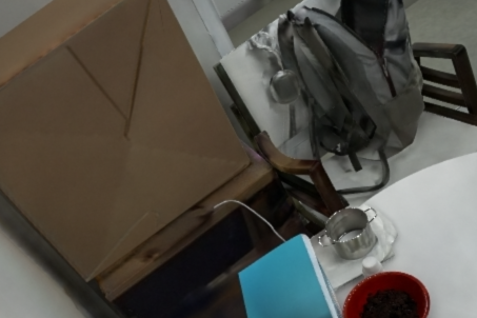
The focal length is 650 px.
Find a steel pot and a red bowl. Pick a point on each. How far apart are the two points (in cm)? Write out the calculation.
Steel pot: pixel (357, 246), depth ≈ 133.8 cm
Red bowl: pixel (408, 281), depth ≈ 124.0 cm
Difference in the image plane ≈ 10.5 cm
Depth difference = 133.8 - 124.0 = 9.8 cm
Total distance = √(difference in the image plane² + depth difference²) = √(10.5² + 9.8²) = 14.4 cm
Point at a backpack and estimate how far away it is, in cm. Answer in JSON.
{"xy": [392, 77], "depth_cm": 166.0}
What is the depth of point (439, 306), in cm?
123.3
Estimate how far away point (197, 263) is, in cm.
169.9
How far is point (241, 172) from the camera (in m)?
1.702
